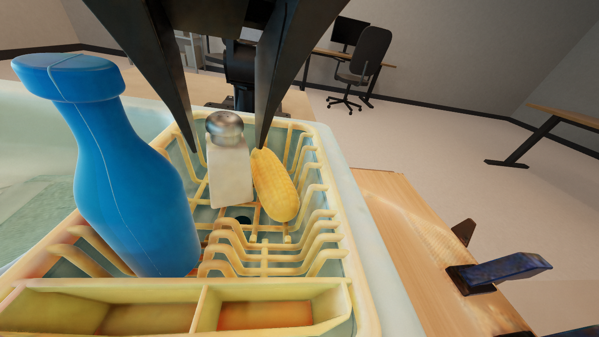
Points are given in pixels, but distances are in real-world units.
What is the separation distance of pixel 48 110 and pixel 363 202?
294 millimetres

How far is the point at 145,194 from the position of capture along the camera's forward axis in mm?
62

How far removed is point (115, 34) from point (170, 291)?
0.099 meters

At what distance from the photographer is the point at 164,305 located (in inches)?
3.53

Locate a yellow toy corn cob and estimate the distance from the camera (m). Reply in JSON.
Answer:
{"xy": [281, 206], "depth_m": 0.134}

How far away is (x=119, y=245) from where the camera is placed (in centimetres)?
6.8

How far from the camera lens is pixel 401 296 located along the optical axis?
0.081m

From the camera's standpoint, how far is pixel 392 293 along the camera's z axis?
0.269 ft

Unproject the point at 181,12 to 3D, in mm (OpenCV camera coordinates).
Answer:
(-65, -86, 100)

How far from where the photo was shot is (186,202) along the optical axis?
8.3cm

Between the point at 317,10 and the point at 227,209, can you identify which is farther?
the point at 227,209

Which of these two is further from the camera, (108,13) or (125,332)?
(125,332)

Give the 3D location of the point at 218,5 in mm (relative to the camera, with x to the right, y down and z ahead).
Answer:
(-42, -85, 94)

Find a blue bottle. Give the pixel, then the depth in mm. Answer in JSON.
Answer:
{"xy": [145, 236], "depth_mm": 69}

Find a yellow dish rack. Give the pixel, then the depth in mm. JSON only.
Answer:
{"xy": [227, 312], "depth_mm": 92}

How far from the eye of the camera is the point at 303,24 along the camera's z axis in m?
0.077

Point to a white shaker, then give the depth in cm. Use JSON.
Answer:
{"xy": [220, 163], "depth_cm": 13.0}

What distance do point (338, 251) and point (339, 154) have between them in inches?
4.04

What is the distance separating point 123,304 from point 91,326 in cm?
1.1

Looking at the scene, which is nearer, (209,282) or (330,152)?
(209,282)

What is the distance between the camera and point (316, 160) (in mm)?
161
